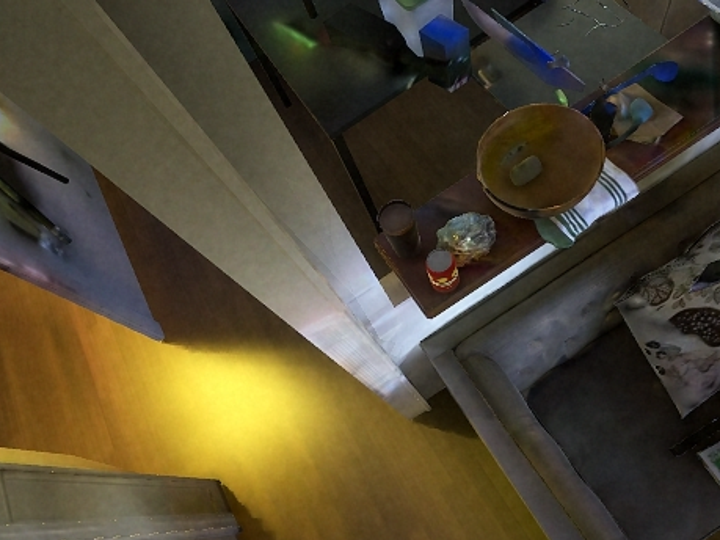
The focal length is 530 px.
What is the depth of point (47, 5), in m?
0.413
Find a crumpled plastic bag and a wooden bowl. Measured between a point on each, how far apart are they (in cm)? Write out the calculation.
Crumpled plastic bag: pixel (472, 242), depth ≈ 121.2 cm
Wooden bowl: pixel (513, 173), depth ≈ 125.9 cm
Difference in the image plane ≈ 19.9 cm
Depth difference = 125.9 - 121.2 = 4.7 cm
Straight-line distance = √(difference in the image plane² + depth difference²) = √(19.9² + 4.7²) = 20.4 cm
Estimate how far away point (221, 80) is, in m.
0.586
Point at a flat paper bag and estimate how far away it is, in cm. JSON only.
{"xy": [665, 113], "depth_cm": 126.3}
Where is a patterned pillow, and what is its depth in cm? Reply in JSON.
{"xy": [662, 325], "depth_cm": 148.0}
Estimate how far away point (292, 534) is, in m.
2.189
